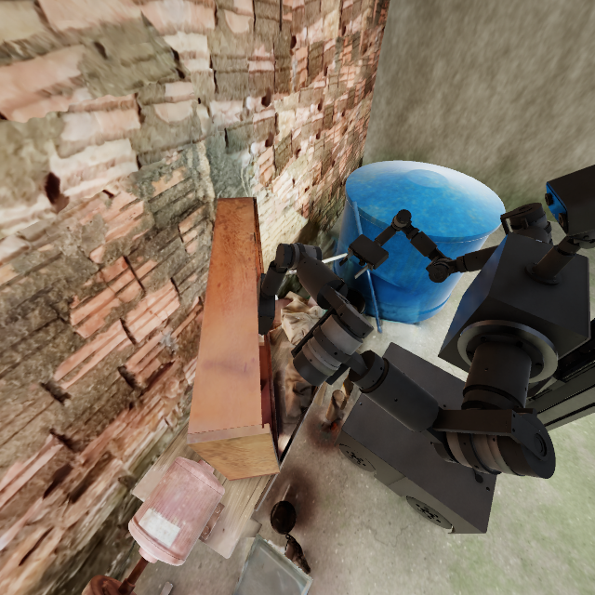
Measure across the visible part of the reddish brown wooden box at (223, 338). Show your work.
Physical span ≈ 61.1 cm
Opposite edges: (214, 226), (235, 480)
Span in the image = √((235 - 214)² + (480 - 226)²) = 255 px
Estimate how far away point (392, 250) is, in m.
1.523
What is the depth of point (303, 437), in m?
1.406
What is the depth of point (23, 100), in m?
0.446
